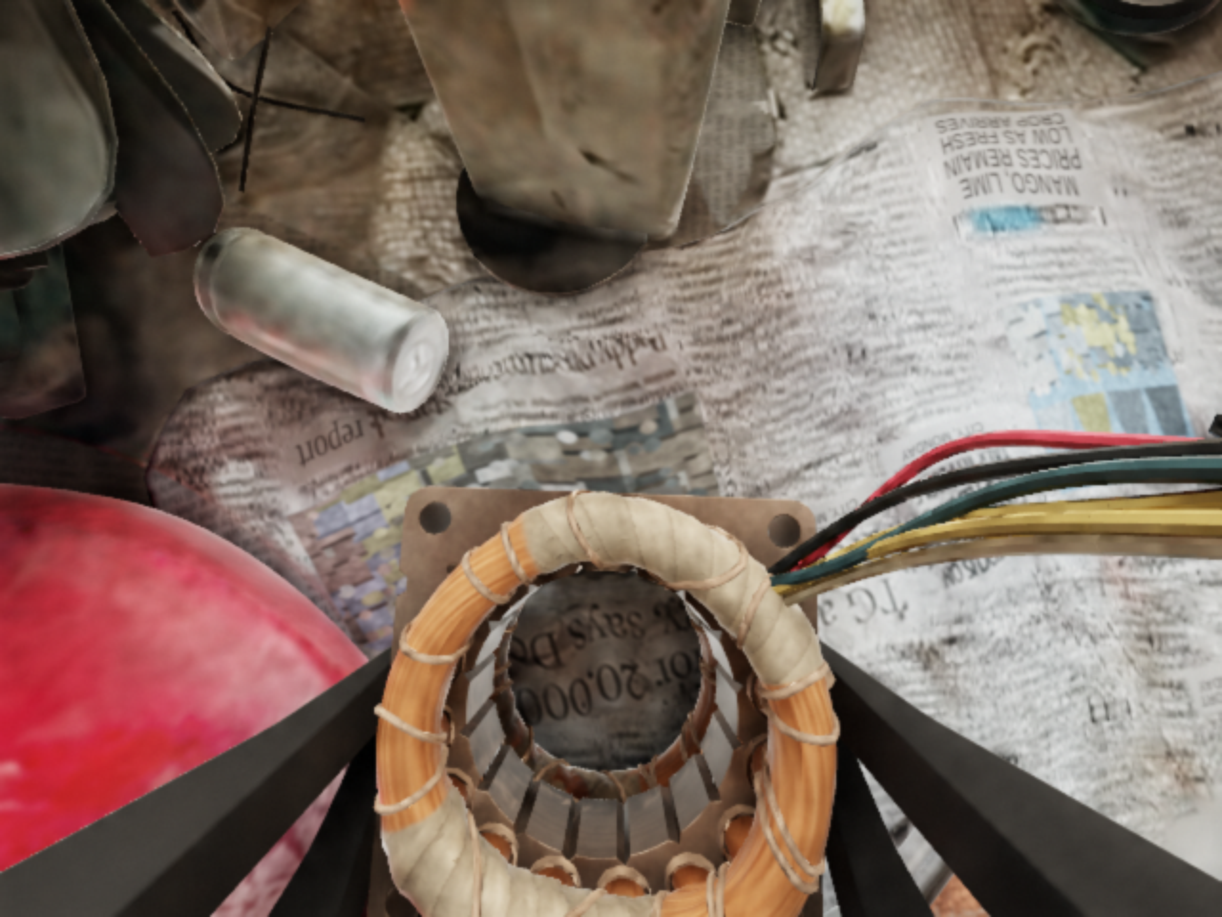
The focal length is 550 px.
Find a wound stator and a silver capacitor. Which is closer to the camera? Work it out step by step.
Wound stator: pixel (650, 837), depth ≈ 9.4 cm
Silver capacitor: pixel (396, 375), depth ≈ 12.1 cm
Comparison: 9.4 < 12.1
Answer: wound stator
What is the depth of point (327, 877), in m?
0.085
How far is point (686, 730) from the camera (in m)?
0.128
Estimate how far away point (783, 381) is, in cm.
14.6
